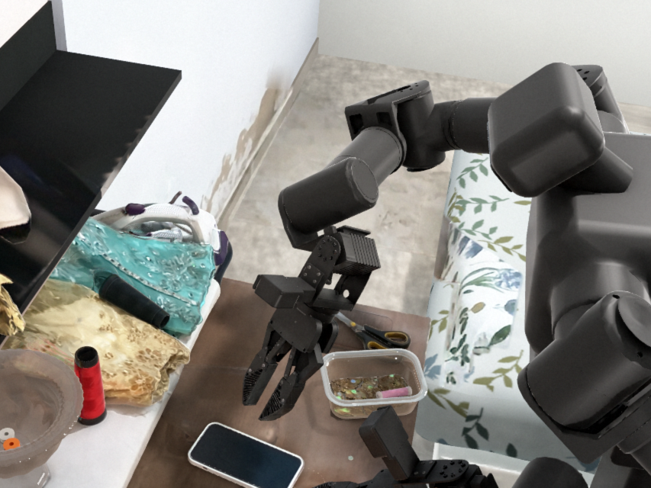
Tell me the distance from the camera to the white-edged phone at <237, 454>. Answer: Approx. 1.40 m
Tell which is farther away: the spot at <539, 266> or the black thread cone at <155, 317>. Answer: The black thread cone at <155, 317>
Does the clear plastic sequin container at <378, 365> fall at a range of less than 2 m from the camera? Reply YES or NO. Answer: YES
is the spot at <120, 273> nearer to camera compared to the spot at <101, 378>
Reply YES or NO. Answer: NO
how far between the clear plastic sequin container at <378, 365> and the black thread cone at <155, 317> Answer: Approx. 0.36 m
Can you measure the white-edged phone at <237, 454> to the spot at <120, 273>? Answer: Approx. 0.36 m
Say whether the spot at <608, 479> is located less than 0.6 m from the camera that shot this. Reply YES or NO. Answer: NO
